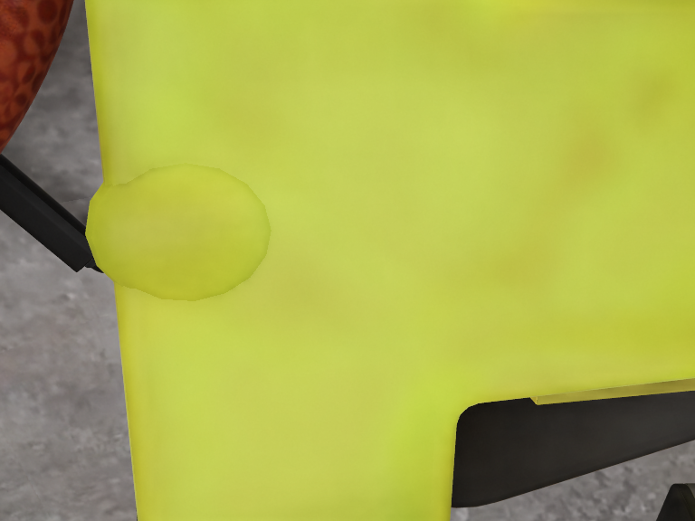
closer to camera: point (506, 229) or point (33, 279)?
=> point (506, 229)
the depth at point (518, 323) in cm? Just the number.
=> 7.3
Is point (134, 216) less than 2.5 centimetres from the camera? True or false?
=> false
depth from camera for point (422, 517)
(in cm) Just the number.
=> 7.8
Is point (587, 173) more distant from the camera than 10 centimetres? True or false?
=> false
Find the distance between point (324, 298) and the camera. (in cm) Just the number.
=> 6.8
